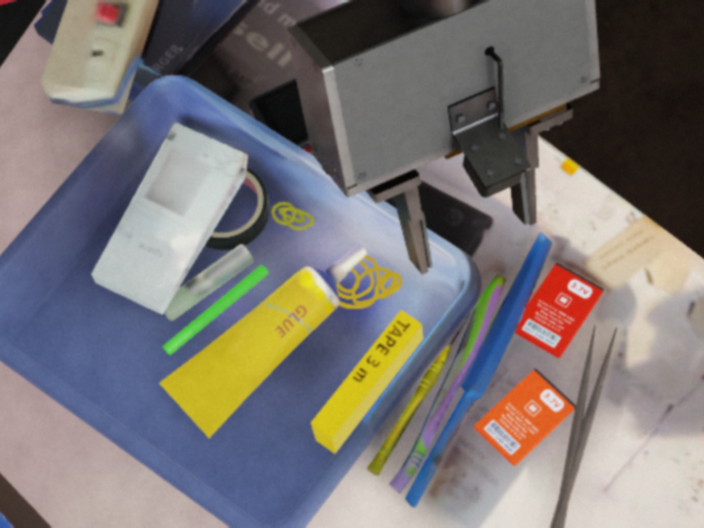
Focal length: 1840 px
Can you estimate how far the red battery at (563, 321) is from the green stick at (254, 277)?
19.1 centimetres.
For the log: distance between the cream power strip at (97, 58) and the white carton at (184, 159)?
8.2 centimetres.
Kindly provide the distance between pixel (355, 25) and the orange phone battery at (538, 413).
29.5 centimetres.
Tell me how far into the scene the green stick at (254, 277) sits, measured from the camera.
113.4 centimetres.
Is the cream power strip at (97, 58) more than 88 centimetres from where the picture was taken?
Yes.
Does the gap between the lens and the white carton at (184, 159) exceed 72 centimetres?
Yes.
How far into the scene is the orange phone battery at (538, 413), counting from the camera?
108.7 centimetres.
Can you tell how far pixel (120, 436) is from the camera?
104.5 centimetres.
